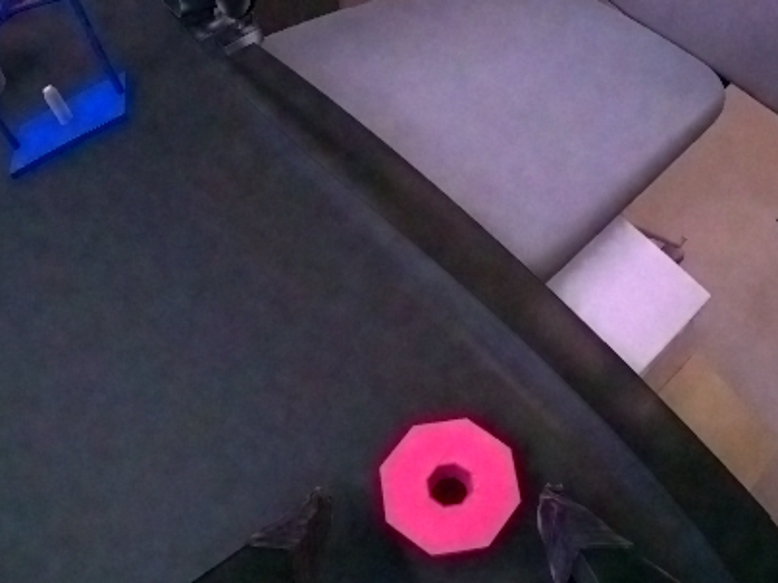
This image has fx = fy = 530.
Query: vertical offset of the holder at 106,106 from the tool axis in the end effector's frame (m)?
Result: up by 0.089
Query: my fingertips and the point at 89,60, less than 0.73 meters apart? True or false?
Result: True.
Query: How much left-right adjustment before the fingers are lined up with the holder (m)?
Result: left by 0.175
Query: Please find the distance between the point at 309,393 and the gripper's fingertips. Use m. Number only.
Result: 0.053
